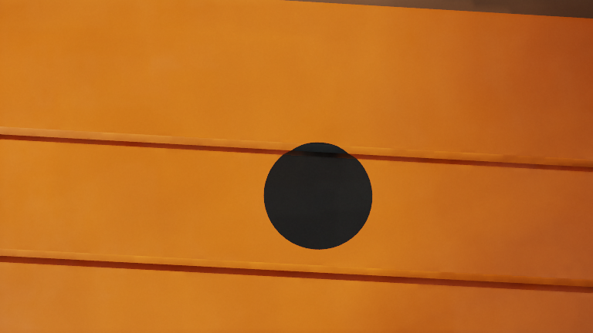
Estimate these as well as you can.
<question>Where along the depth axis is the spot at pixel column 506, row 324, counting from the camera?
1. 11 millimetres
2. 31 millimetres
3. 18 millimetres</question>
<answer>2</answer>
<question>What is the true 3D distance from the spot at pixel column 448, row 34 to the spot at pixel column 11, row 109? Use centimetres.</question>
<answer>2.1 centimetres.</answer>
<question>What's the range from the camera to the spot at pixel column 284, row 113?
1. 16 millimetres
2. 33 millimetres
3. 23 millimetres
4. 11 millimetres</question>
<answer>2</answer>
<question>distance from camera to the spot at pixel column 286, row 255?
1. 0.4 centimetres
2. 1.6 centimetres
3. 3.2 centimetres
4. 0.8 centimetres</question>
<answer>3</answer>
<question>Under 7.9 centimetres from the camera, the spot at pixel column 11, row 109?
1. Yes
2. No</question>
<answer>1</answer>
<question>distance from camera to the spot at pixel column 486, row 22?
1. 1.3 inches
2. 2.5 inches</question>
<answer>1</answer>
